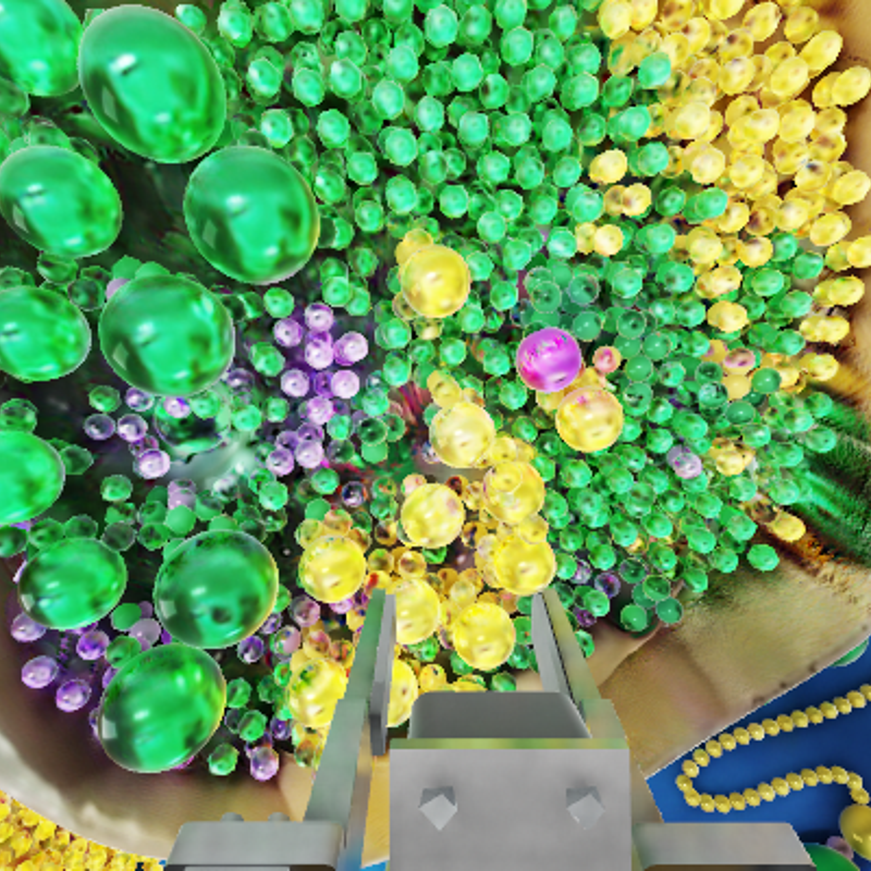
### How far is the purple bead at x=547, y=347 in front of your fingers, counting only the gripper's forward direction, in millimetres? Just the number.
93

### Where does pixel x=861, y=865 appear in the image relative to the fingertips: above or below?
Below.

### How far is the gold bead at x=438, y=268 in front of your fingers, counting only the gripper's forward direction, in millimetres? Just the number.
86

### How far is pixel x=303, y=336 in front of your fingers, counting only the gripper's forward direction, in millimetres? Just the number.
137

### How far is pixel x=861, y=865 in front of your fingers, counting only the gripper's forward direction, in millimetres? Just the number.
85

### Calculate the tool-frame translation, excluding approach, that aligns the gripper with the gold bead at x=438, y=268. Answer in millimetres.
left 8, up 95

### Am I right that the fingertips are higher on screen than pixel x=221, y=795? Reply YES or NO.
YES.

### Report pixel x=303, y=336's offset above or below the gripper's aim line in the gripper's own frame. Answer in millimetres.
up 58

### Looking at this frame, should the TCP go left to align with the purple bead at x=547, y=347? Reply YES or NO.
NO.

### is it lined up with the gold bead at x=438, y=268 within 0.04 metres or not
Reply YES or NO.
NO.

